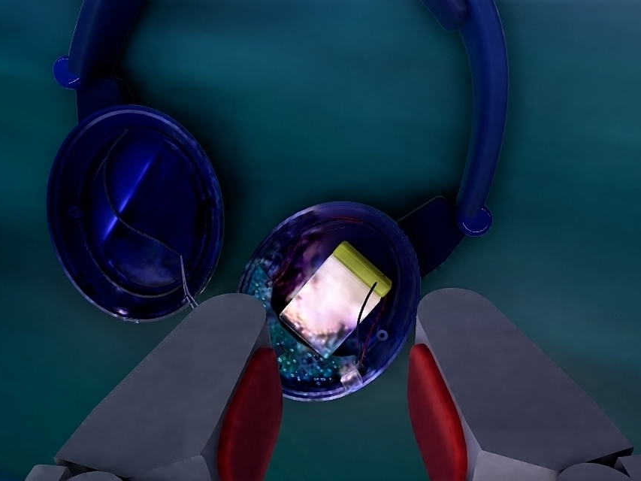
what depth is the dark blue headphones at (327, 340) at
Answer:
7.5 inches
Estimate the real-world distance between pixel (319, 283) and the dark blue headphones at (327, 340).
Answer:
0.9 inches
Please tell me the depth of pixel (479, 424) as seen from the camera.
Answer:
3.6 inches
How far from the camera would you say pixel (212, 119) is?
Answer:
8.1 inches
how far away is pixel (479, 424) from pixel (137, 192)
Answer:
6.4 inches
